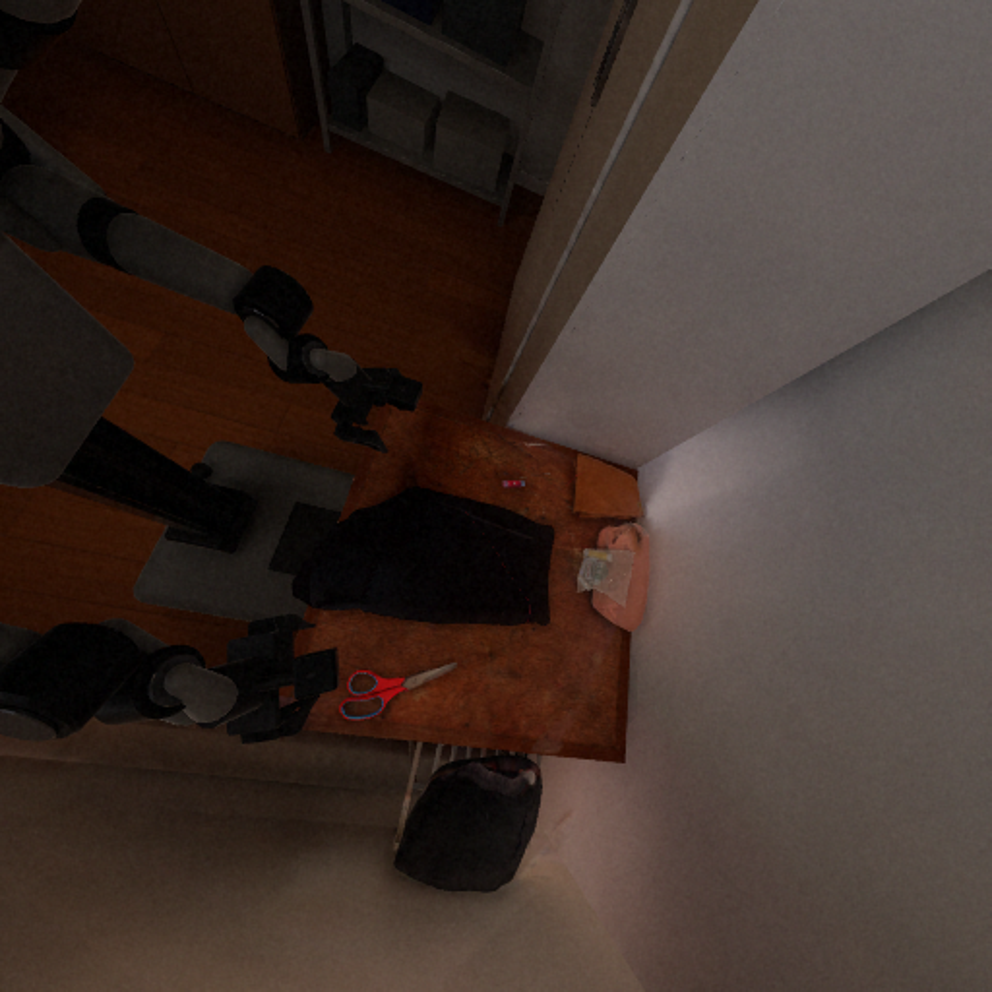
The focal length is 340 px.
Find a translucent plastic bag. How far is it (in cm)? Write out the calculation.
Location: (613, 568)
Opposite edges: (579, 570), (629, 579)
Size in pixels = sqrt((629 - 579)**2 + (579 - 570)**2) = 51 px
Physical size ~ 10.3 cm
Depth = focal length * physical size / size in pixels = 340 * 10.3 / 51 = 68.7 cm
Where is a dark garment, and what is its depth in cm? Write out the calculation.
Location: (409, 537)
Opposite edges: (315, 541), (548, 570)
Size in pixels = sqrt((548 - 315)**2 + (570 - 541)**2) = 235 px
Physical size ~ 46.6 cm
Depth = focal length * physical size / size in pixels = 340 * 46.6 / 235 = 67.4 cm
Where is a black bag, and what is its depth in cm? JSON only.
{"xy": [446, 822], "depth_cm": 60.5}
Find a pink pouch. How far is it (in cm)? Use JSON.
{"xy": [611, 541], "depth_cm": 74.4}
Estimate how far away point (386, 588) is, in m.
0.640
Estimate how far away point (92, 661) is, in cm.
24.8
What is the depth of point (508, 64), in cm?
137.4
